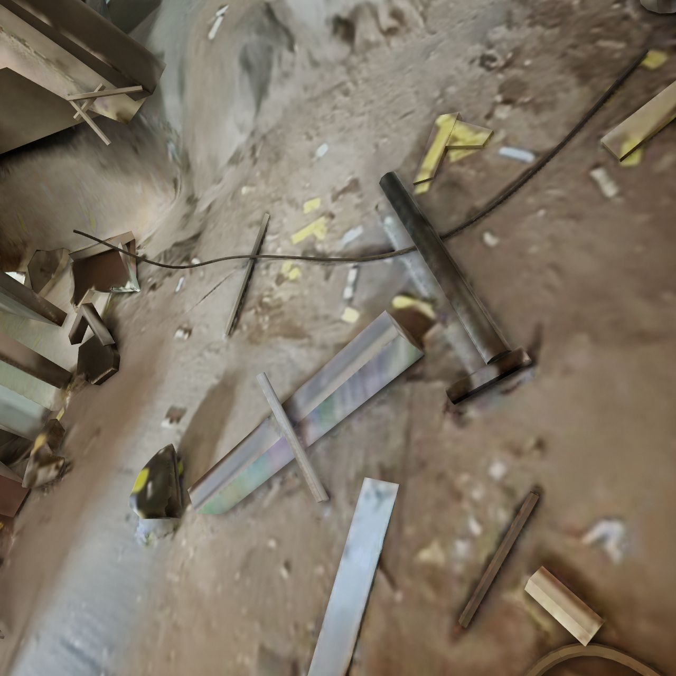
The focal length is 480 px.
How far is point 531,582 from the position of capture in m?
0.373

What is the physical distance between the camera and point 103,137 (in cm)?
69.0

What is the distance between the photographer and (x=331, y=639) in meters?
0.472

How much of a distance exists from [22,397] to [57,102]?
53.4cm

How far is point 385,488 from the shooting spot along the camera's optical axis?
49.0 centimetres

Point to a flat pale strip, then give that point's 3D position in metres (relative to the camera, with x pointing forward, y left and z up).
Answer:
[376,515], at (0.486, -0.039, -0.180)

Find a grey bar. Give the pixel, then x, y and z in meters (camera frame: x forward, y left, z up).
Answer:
(366, 355), at (0.475, -0.028, -0.017)

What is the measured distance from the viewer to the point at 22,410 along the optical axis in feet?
3.017

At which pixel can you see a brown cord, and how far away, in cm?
(391, 254), 56.2 cm

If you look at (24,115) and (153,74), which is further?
(24,115)

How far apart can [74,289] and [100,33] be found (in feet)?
1.716

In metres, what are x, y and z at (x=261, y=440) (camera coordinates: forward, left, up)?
(0.535, 0.085, -0.114)

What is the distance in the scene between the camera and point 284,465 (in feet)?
1.879

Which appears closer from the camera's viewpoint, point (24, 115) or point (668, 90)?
point (668, 90)

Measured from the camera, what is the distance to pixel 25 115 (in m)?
0.867

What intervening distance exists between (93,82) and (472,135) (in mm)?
531

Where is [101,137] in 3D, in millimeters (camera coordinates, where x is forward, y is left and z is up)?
(690, 340, 288)

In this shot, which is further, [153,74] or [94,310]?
[94,310]

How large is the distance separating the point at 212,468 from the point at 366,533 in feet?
0.666

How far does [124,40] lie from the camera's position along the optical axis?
650mm

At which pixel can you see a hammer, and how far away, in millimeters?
(501, 363), 444 millimeters
